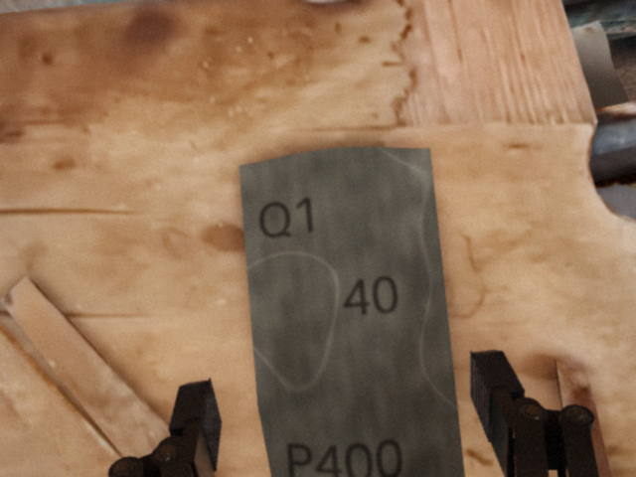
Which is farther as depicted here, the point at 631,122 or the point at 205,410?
the point at 631,122

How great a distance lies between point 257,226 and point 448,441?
9.5 centimetres

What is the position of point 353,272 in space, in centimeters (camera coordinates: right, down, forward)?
(1.1, 1.1, 19.6)

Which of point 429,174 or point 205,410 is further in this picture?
point 429,174

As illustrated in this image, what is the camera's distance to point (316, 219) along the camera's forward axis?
19.9 cm

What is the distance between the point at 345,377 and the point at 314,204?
0.056 metres

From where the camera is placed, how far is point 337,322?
0.195m

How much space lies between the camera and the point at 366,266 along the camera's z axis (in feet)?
0.646

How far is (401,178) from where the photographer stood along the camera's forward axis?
207 mm

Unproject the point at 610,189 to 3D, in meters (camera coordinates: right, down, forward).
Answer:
(0.151, -0.025, 0.319)

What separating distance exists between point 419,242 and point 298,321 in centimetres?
4.8

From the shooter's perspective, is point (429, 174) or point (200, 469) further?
point (429, 174)

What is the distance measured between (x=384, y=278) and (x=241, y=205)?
0.055m

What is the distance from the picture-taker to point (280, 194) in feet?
0.673

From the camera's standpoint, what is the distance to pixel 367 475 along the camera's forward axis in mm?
191

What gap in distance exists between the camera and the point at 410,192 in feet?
0.681

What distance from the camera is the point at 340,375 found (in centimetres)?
19.4
